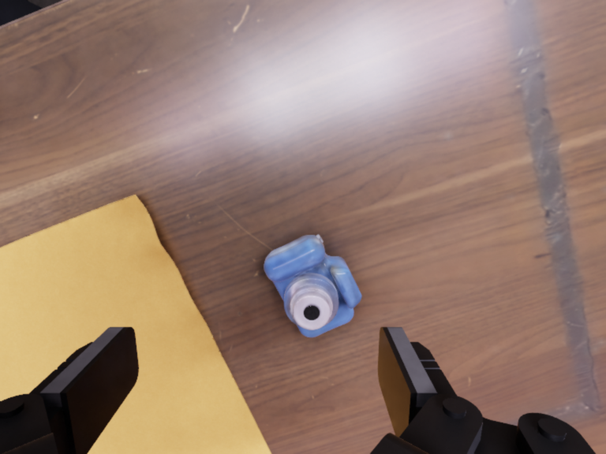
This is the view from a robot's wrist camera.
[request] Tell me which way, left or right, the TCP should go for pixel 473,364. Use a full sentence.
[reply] Horizontally, pixel 473,364 is offset from the gripper to the right.
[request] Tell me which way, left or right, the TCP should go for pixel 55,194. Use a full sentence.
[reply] Horizontally, pixel 55,194 is offset from the gripper to the left.
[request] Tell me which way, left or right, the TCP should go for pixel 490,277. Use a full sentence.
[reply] Horizontally, pixel 490,277 is offset from the gripper to the right.
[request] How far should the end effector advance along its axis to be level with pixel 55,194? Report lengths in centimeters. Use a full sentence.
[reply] The gripper's remaining advance to be level with pixel 55,194 is 17 centimeters.
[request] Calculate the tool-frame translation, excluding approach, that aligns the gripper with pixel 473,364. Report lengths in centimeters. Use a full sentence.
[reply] The alignment correction needed for pixel 473,364 in the gripper's own frame is 17 centimeters right and 12 centimeters down.
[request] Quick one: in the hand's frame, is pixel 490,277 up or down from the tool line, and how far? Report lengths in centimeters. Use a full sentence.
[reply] In the tool frame, the vertical correction needed to align with pixel 490,277 is 4 centimeters down.
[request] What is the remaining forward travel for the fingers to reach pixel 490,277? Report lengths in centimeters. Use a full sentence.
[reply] The approach-axis offset between the TCP and pixel 490,277 is 17 centimeters.
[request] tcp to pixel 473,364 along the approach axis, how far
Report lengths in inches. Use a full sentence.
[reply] In the gripper's forward direction, the gap from the tips to pixel 473,364 measures 7 inches.
